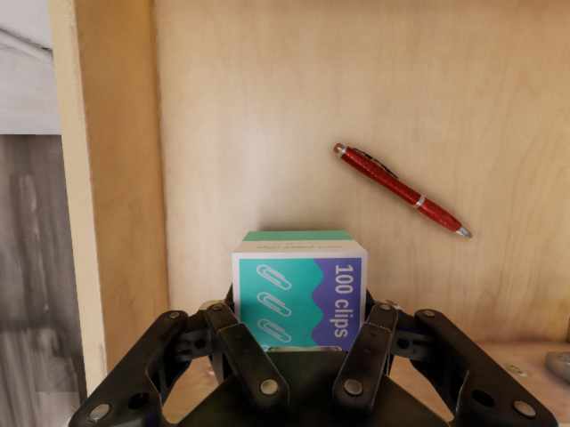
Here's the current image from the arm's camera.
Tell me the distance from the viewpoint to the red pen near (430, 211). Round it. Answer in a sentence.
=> In camera coordinates, the red pen near (430, 211) has a depth of 21cm.
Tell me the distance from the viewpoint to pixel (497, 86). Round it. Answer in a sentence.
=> In camera coordinates, pixel (497, 86) has a depth of 21cm.
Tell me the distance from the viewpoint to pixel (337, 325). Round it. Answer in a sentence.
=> In camera coordinates, pixel (337, 325) has a depth of 14cm.
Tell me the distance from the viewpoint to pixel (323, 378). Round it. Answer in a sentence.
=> In camera coordinates, pixel (323, 378) has a depth of 9cm.
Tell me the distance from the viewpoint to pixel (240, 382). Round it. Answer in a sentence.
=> In camera coordinates, pixel (240, 382) has a depth of 9cm.
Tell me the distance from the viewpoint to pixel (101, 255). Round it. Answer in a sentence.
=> In camera coordinates, pixel (101, 255) has a depth of 14cm.
